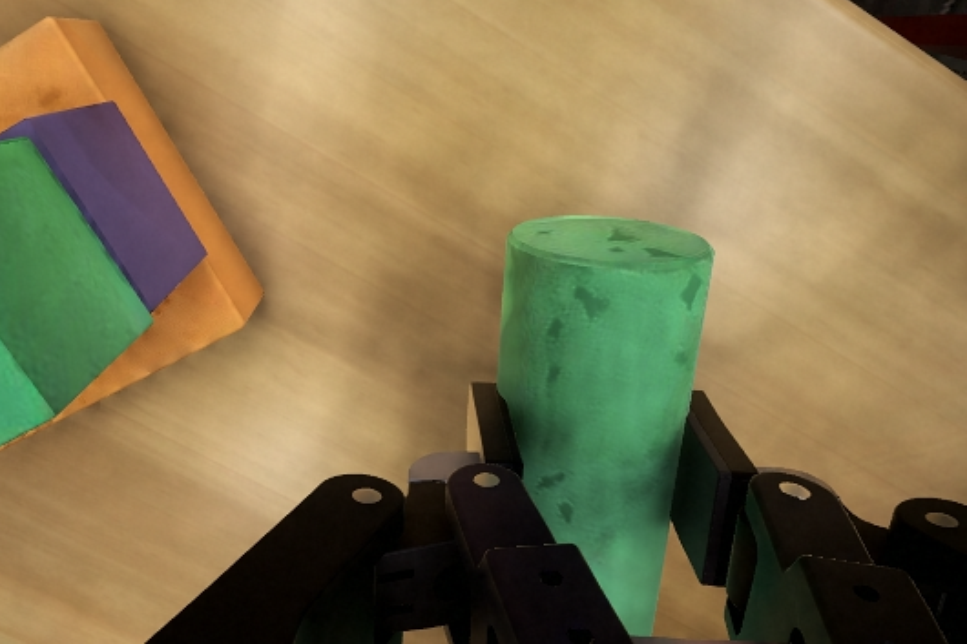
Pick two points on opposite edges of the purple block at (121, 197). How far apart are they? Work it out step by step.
Physical size ≈ 4.0 cm
Edges: (41, 115), (192, 269)
Size in the image = √((192 − 41)² + (269 − 115)²) = 216 px
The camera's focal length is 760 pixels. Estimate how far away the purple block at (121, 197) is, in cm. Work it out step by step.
Depth = focal length × physical size ÷ size in the image = 760 × 4.0 ÷ 216 = 14.1 cm
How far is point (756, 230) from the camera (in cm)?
18.4
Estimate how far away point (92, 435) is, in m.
0.207
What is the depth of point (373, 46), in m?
0.172
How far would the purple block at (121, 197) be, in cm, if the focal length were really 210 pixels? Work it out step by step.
Depth = focal length × physical size ÷ size in the image = 210 × 4.0 ÷ 216 = 3.9 cm
